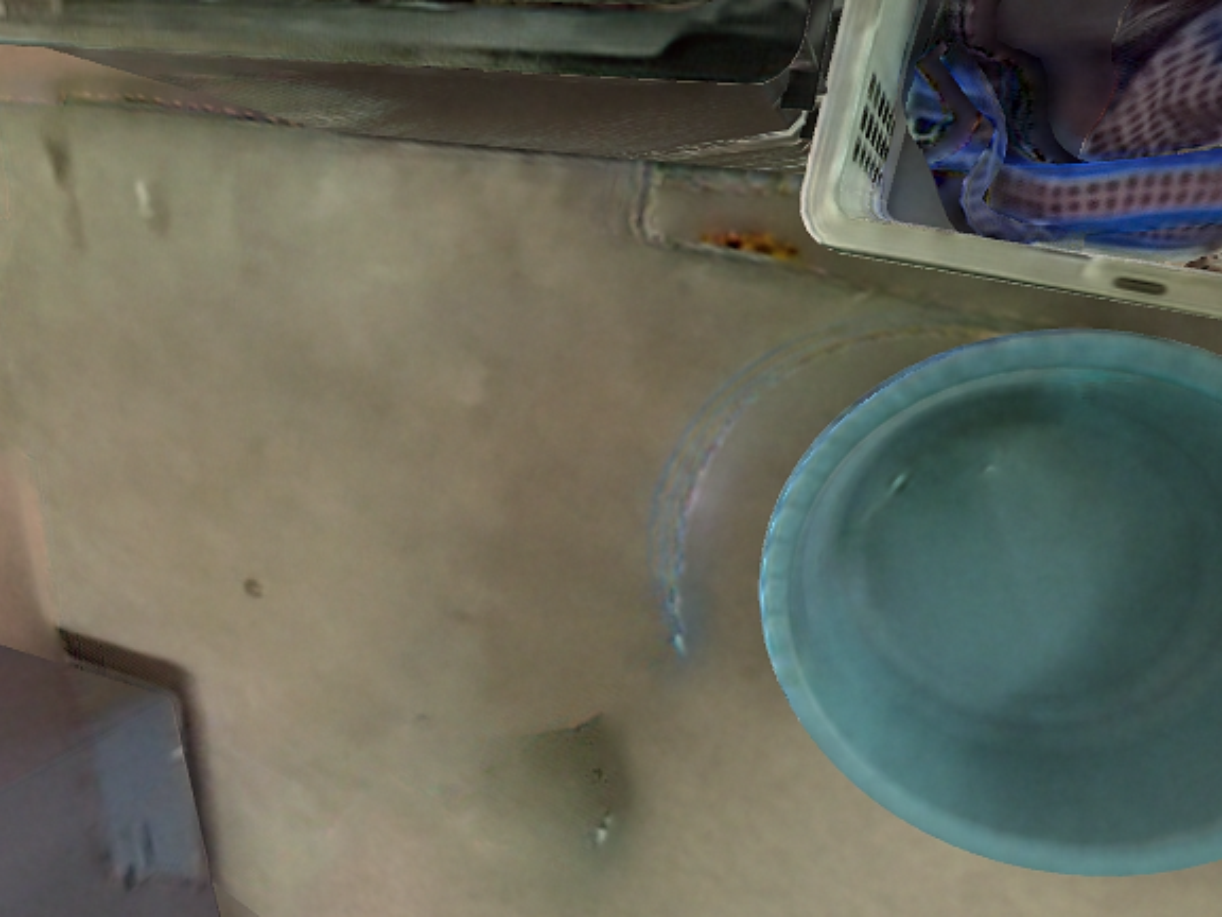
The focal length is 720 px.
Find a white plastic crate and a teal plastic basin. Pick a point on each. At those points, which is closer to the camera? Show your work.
White plastic crate: pixel (858, 196), depth ≈ 40.5 cm
Teal plastic basin: pixel (1066, 595), depth ≈ 50.3 cm
Compare the depths: 40.5 < 50.3
Closer to the camera: white plastic crate
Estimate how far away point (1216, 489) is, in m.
0.45
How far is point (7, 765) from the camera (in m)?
0.74
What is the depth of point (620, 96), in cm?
34.9
